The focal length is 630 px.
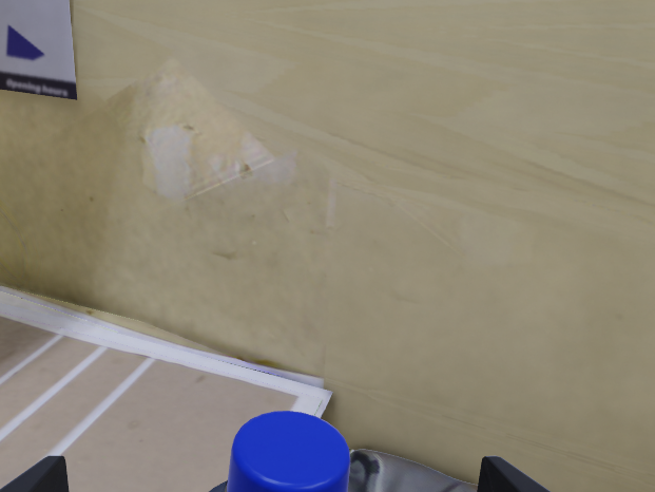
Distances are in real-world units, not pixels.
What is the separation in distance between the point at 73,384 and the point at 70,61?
277 millimetres

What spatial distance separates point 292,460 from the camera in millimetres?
156

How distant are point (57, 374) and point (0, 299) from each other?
0.158 meters

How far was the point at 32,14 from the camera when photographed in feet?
1.728

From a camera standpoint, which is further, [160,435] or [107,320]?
[107,320]

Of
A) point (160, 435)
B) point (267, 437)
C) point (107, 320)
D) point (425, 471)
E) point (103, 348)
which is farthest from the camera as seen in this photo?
point (107, 320)

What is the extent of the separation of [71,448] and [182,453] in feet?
0.267

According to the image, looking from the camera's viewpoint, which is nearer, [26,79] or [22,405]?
[22,405]

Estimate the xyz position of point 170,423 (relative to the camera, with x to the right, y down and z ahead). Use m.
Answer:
(-0.123, 0.137, 0.494)

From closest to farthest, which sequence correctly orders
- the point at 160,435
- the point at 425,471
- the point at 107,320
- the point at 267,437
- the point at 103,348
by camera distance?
1. the point at 267,437
2. the point at 160,435
3. the point at 425,471
4. the point at 103,348
5. the point at 107,320

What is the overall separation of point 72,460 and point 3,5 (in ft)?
1.287

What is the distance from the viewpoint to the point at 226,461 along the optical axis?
0.464m

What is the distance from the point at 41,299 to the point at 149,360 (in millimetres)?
162

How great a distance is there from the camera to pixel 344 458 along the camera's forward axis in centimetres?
16.0

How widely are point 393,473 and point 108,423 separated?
0.753ft

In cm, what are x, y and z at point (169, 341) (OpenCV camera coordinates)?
(-15.2, 9.0, 60.0)

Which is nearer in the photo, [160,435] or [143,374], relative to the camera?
[160,435]

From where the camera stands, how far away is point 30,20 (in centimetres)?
53.0

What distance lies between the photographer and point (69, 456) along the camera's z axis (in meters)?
0.454

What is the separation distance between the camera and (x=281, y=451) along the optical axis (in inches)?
6.25

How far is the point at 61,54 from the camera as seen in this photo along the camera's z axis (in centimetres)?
53.0

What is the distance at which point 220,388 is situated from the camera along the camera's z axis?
21.26 inches

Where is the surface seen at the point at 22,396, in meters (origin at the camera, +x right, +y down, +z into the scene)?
(-0.247, 0.121, 0.507)
